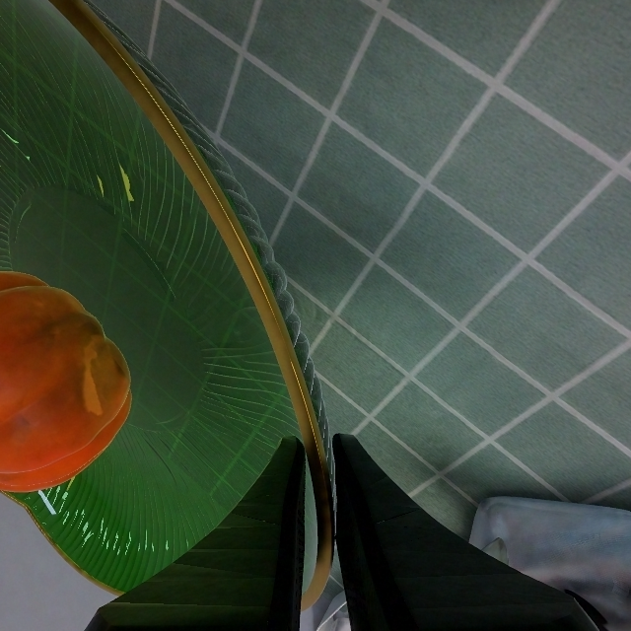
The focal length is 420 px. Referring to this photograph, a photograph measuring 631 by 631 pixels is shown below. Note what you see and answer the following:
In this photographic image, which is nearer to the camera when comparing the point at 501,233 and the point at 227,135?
the point at 501,233

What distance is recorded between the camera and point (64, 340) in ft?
0.45

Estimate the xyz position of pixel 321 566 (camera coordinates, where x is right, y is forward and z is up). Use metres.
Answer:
(0.001, 0.092, -0.055)

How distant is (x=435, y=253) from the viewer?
0.17 m

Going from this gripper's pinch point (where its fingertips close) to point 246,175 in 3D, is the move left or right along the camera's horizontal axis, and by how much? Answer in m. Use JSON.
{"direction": "left", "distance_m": 0.034}

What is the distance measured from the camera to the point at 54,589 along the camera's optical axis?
0.892ft

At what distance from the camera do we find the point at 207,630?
0.04 meters

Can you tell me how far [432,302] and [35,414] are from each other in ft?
0.50

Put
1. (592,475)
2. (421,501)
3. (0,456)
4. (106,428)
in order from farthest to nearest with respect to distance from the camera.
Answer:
1. (421,501)
2. (592,475)
3. (106,428)
4. (0,456)

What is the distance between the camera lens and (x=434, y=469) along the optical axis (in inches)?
8.76

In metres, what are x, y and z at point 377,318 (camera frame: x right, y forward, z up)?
(0.030, 0.199, -0.002)

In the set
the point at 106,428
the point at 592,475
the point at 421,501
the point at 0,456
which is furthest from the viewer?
the point at 421,501

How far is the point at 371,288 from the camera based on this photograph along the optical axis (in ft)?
0.64

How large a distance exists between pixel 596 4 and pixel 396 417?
0.587 feet

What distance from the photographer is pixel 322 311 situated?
21.3 cm

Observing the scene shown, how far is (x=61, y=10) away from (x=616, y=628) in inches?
8.87

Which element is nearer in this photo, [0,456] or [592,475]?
[0,456]

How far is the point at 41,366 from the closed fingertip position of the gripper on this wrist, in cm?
9.2

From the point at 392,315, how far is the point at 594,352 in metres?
0.08

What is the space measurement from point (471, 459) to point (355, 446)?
0.444ft

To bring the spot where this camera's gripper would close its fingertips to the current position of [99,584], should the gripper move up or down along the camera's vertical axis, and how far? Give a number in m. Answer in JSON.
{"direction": "down", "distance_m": 0.085}

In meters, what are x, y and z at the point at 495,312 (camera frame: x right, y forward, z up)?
(0.074, 0.170, 0.001)

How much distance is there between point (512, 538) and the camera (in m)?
0.20

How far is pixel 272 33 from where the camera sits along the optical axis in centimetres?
16.6

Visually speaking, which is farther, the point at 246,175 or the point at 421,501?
the point at 421,501

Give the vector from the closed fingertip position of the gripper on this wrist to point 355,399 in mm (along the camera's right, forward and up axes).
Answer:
(21, 115, -5)
